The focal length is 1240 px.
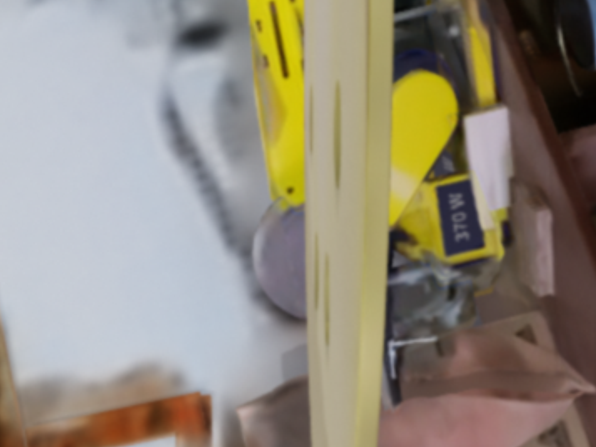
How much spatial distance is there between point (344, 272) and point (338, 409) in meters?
0.01

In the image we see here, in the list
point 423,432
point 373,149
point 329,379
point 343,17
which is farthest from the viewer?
point 423,432

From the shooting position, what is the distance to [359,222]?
0.08 m

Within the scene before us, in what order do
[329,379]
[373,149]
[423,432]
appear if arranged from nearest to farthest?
[373,149], [329,379], [423,432]

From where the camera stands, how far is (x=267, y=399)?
1.44 metres

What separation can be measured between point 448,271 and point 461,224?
0.06 meters

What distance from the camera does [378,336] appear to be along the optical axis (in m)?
0.08

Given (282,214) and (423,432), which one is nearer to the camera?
(423,432)

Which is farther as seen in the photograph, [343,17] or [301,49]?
[301,49]

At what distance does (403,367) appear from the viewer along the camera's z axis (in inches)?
55.83

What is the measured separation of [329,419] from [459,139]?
1.29 metres

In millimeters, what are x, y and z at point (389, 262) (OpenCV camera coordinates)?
(106, 45, 1436)

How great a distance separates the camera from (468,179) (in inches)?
55.20

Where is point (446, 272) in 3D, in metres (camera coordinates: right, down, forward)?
(0.164, 0.054, 1.376)

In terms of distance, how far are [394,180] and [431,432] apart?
273 mm

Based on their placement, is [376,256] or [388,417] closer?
[376,256]

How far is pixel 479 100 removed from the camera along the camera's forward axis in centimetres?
139.1

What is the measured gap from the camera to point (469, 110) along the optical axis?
1.39 m

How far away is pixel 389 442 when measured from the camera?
1.31 metres

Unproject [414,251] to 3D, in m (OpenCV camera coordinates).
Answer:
(0.133, 0.031, 1.418)

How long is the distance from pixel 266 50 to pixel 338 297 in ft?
4.52

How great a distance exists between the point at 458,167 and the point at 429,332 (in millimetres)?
189

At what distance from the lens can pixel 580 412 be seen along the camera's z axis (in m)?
1.40
